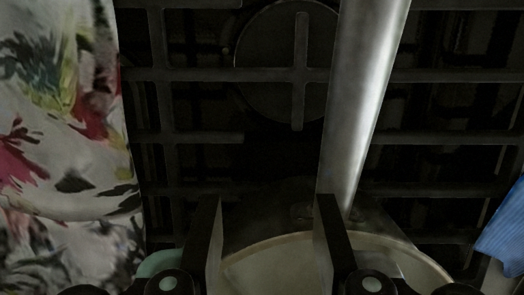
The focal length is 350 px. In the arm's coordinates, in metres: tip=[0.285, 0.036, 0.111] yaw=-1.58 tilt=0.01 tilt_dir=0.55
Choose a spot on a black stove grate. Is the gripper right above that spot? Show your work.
Black stove grate: at (299, 81)
Where the gripper would land: (265, 86)
Gap right in the image ≈ 0.025 m
Gap up in the image ≈ 0.013 m
Image right, in the arm's axes = (cos(yaw), sin(yaw)) = (cos(-1.58), sin(-1.58)) = (-0.009, -1.000)
Image up, in the arm's axes = (-sin(yaw), cos(yaw)) = (1.000, -0.009)
Move = gap right × image right + gap up × image up = 0.025 × (-0.009, -1.000) + 0.013 × (1.000, -0.009) = (0.013, -0.025) m
Target = tip + move = (0.285, 0.036) + (0.013, -0.025) = (0.298, 0.011) m
Distance to move = √(0.013² + (-0.025)²) = 0.028 m
Lined up (within 0.02 m)? 0.028 ≥ 0.02, so no
